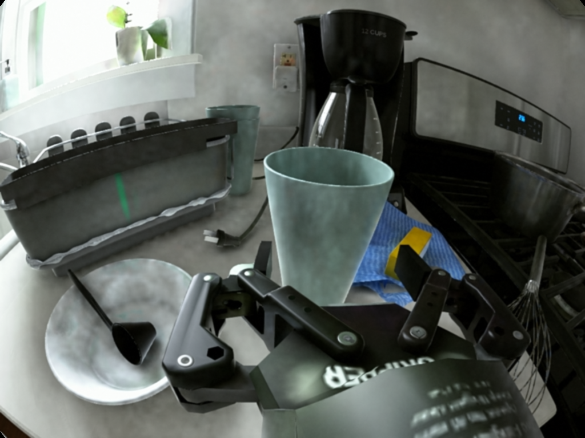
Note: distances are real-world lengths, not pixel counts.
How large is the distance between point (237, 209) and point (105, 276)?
0.728ft

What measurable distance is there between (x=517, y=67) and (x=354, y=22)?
2.447 feet

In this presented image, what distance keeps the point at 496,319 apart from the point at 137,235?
1.137ft

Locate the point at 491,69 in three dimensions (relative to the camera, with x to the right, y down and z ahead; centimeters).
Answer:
(60.9, -45.7, 49.1)

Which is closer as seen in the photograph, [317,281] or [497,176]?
[317,281]

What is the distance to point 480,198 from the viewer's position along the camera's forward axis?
0.387 meters

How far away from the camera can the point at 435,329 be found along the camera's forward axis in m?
0.072

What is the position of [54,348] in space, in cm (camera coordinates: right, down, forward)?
(-17.2, 9.4, 10.3)

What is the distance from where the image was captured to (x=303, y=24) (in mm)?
331

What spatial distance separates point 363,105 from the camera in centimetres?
26.8

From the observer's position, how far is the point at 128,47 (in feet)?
1.355

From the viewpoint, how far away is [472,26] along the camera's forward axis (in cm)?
42.9

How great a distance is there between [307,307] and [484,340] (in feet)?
0.247

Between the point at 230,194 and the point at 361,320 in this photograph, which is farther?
the point at 230,194

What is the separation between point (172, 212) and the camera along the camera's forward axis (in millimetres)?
274

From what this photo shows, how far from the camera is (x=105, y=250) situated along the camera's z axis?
24.4 centimetres

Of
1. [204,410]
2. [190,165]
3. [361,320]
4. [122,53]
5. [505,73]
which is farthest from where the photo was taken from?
[505,73]
